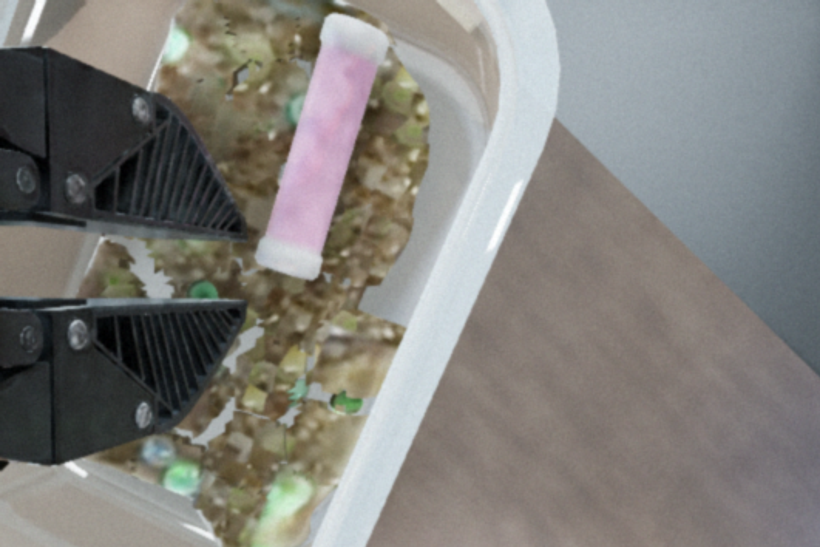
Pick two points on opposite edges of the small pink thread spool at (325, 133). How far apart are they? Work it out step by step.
Real size ~ 5.5 cm
Edges: (283, 273), (360, 20)
Size in the image = sqrt((360 - 283)**2 + (273 - 20)**2) = 264 px
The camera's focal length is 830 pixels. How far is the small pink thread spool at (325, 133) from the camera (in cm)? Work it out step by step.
Distance from the camera = focal length * real size / size in the image = 830 * 5.5 / 264 = 17.3 cm
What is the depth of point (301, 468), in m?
0.198
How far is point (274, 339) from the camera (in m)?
0.196
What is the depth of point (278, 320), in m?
0.195
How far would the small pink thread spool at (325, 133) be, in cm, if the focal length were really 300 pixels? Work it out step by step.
Distance from the camera = focal length * real size / size in the image = 300 * 5.5 / 264 = 6.2 cm
